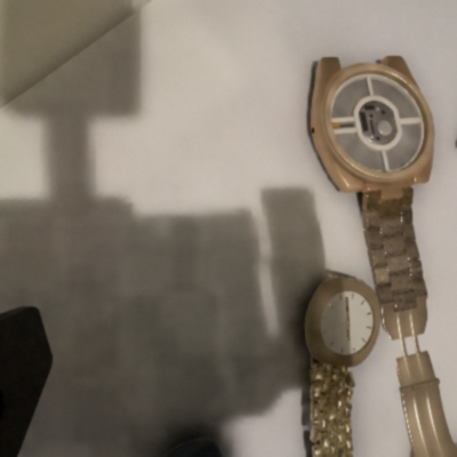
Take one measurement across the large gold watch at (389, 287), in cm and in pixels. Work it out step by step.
Actual span: about 15.0 cm
Opposite edges: (365, 63), (404, 419)
Apparent span = sqrt((404 - 365)^2 + (419 - 63)^2) = 358 px
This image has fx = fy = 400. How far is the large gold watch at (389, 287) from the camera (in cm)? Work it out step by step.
Depth = focal length * actual span / apparent span = 400 * 15.0 / 358 = 16.8 cm
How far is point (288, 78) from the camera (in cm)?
17.4
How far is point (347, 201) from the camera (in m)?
0.172
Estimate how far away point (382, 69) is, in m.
0.172
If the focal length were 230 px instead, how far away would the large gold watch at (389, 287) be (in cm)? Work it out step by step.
Depth = focal length * actual span / apparent span = 230 * 15.0 / 358 = 9.6 cm
